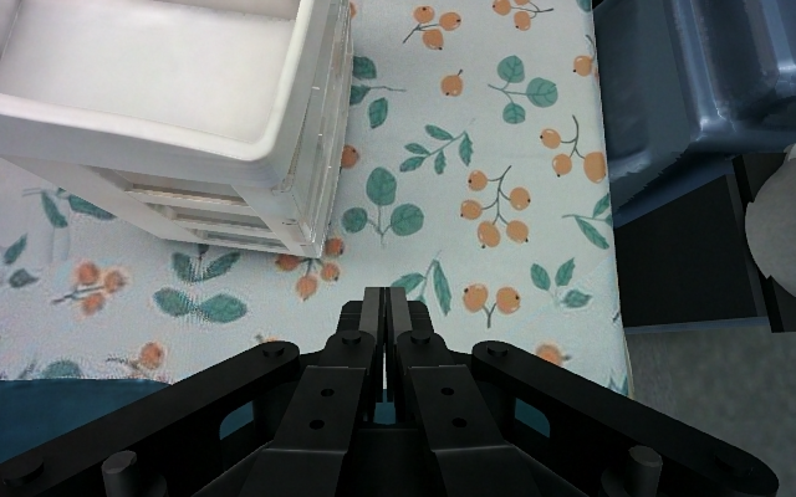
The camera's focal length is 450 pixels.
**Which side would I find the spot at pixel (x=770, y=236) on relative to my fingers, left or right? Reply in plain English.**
Going by the photo, right.

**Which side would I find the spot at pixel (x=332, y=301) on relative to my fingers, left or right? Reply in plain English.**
Going by the photo, left.

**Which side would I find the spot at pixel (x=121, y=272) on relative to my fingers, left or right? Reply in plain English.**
Going by the photo, left.

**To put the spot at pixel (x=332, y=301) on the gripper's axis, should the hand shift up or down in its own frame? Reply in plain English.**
Move the gripper down.

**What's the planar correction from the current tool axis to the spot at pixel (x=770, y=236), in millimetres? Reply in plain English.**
It's 347 mm right and 35 mm down in the gripper's frame.

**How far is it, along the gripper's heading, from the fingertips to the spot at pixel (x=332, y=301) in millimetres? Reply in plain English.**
232 mm forward.

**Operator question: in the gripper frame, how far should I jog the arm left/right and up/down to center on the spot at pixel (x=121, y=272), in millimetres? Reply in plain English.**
It's 230 mm left and 63 mm down.

